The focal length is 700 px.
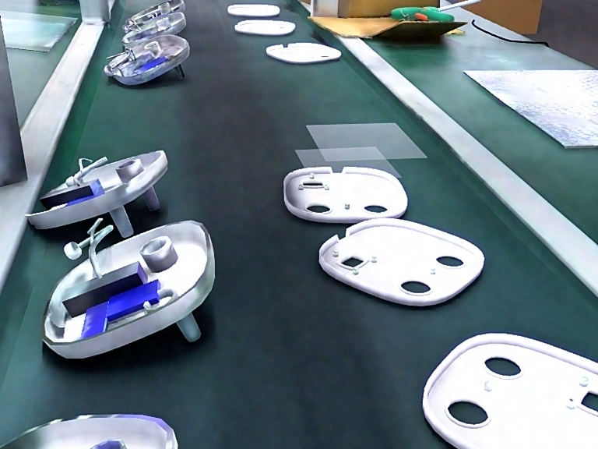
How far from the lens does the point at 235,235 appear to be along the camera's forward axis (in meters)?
0.56

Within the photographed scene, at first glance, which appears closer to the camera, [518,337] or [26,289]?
[518,337]

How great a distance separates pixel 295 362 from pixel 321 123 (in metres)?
0.47

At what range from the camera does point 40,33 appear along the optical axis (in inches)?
44.83

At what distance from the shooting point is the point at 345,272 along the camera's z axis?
0.51 metres

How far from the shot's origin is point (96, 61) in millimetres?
1038

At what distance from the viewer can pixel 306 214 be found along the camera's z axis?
587 mm

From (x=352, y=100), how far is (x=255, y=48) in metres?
0.34

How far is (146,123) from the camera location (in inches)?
32.17

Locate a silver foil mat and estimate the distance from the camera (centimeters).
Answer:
(571, 100), 86.9 centimeters

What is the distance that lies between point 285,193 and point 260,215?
35 mm

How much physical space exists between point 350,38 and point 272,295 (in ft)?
2.57

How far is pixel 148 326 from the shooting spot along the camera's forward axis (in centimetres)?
39.1

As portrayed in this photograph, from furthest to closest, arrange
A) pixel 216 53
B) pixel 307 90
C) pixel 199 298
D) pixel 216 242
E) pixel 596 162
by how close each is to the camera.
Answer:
pixel 216 53 > pixel 307 90 > pixel 596 162 > pixel 216 242 > pixel 199 298

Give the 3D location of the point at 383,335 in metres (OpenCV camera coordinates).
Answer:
(0.054, 0.071, 0.444)

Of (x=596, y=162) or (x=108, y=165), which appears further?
(x=596, y=162)

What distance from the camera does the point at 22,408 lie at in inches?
14.77

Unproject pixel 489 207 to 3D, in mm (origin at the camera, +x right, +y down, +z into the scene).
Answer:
(171, -15, 628)
